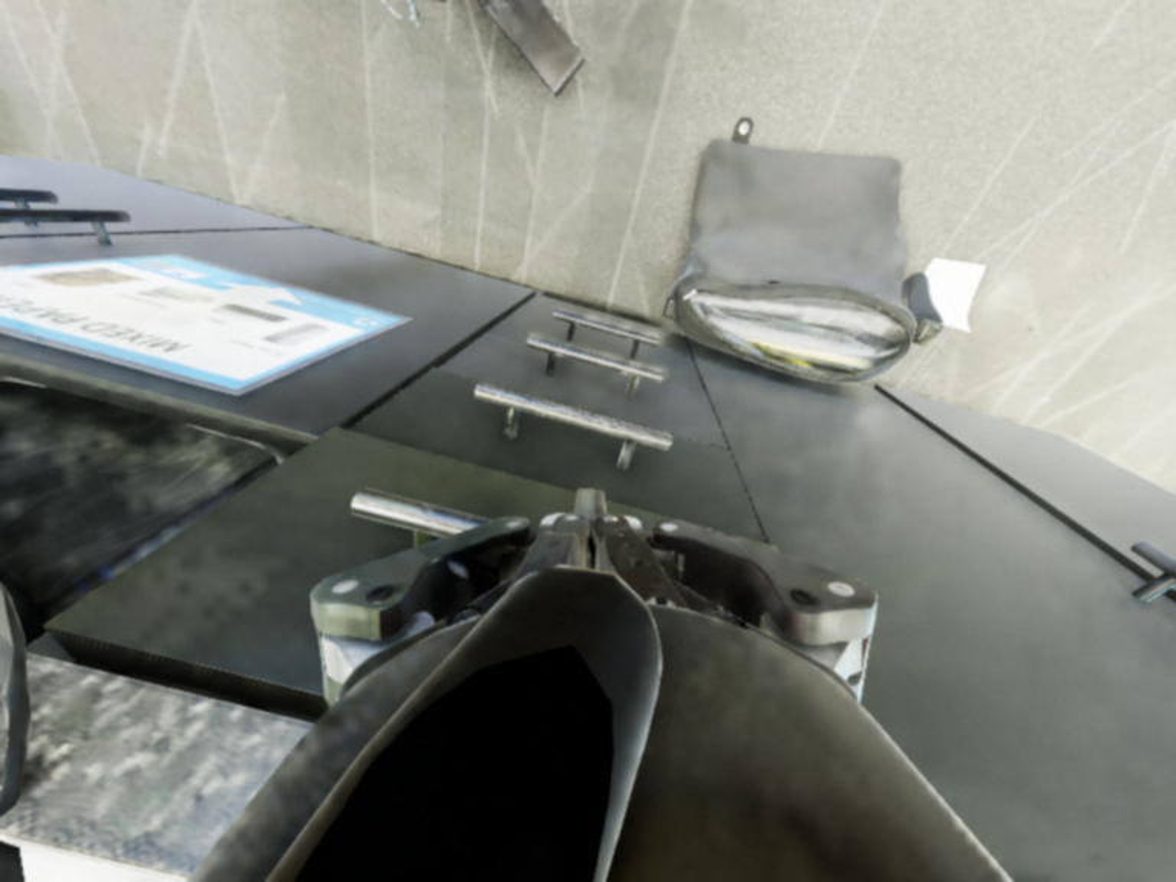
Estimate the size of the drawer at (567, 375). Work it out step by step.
True span ≈ 30.2 cm
Opposite edges: (467, 347), (716, 417)
Apparent span = √((716 − 467)² + (417 − 347)²) = 259 px
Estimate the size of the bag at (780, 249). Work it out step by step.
True span ≈ 45.5 cm
Opposite edges: (690, 224), (930, 291)
Apparent span = √((930 − 690)² + (291 − 224)²) = 249 px
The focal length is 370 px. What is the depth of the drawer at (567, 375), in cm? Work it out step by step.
Distance from the camera = focal length × true span / apparent span = 370 × 30.2 / 259 = 43.1 cm
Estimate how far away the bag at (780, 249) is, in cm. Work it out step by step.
Distance from the camera = focal length × true span / apparent span = 370 × 45.5 / 249 = 67.6 cm
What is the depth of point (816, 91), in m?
0.62
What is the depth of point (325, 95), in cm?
70.3
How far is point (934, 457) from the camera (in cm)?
50.2
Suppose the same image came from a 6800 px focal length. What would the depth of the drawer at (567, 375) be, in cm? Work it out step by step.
Distance from the camera = focal length × true span / apparent span = 6800 × 30.2 / 259 = 792.9 cm
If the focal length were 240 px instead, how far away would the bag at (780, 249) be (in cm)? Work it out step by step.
Distance from the camera = focal length × true span / apparent span = 240 × 45.5 / 249 = 43.9 cm
